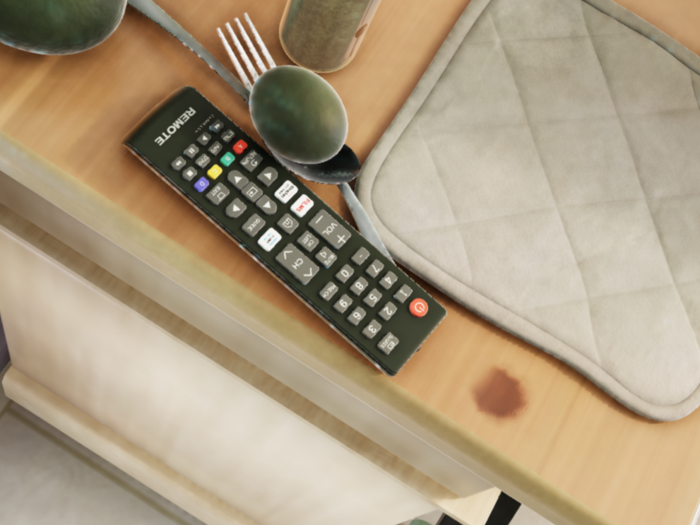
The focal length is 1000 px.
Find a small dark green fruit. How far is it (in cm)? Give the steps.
Location: (287, 102)
Opposite edges: (259, 76), (337, 153)
Span in the image = √((337 − 259)² + (153 − 76)²) = 110 px
Real span ≈ 5.1 cm
Distance from the camera = focal length × real span / span in the image = 1000 × 5.1 / 110 = 46.4 cm
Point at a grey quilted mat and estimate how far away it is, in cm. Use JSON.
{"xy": [597, 194], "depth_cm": 53.6}
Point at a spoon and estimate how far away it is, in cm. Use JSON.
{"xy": [178, 32], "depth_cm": 50.3}
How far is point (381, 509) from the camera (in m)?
0.89
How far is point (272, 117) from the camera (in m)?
0.46
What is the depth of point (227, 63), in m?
0.52
